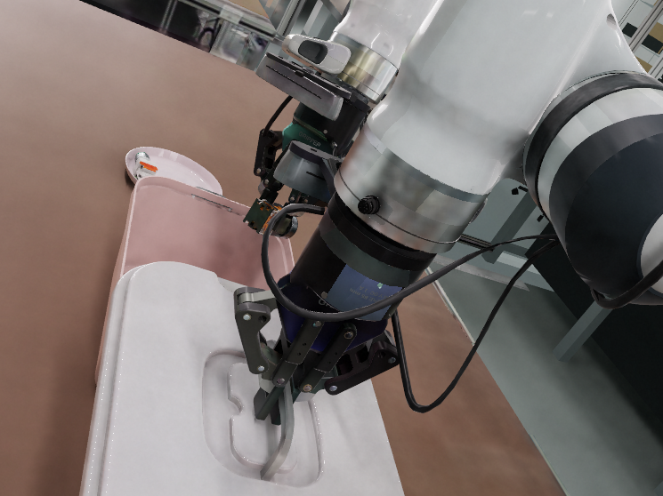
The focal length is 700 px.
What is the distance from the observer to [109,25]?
179.5cm

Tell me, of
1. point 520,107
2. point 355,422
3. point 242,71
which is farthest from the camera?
point 242,71

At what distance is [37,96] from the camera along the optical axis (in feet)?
4.270

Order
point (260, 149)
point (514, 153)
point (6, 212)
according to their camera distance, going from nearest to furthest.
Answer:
1. point (514, 153)
2. point (260, 149)
3. point (6, 212)

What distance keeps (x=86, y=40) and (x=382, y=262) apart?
4.757 ft

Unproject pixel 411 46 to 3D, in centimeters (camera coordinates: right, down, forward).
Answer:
(4.5, -11.4, 39.1)

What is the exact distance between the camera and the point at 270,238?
40.57 inches

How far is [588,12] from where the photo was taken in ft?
1.166

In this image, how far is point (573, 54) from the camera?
36.9 cm

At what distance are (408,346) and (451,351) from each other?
4.26 inches

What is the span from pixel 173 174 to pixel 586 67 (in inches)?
40.15

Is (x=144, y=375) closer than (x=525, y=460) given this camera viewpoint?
Yes

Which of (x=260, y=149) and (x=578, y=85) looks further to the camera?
(x=260, y=149)

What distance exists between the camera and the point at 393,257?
1.379 feet

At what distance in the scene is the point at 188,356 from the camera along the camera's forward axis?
544 millimetres

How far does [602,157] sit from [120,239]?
2.835 ft

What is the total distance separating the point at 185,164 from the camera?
4.407ft

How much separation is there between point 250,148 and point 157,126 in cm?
23.3

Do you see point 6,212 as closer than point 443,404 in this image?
Yes

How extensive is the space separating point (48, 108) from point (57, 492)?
82.0cm

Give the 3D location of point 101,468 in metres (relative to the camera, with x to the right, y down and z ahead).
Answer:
(-0.140, 0.134, 0.432)

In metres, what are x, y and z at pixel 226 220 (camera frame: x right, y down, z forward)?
(-0.154, -0.040, 1.023)

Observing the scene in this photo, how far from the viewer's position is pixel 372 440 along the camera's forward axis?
1.866 ft
